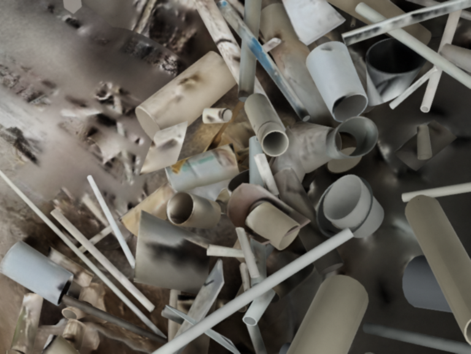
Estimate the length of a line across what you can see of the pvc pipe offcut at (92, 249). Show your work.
Real size: about 36.5 cm
Edges: (52, 210), (153, 309)
Apparent size = sqrt((153 - 52)^2 + (309 - 210)^2) = 141 px
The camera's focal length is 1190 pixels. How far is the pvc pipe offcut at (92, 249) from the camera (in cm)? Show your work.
Depth = focal length * real size / apparent size = 1190 * 36.5 / 141 = 308.0 cm
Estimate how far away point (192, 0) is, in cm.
304.8
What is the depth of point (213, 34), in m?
3.027
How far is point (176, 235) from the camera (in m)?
2.835
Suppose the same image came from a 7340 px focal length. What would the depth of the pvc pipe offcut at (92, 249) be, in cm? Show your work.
Depth = focal length * real size / apparent size = 7340 * 36.5 / 141 = 1900.1 cm
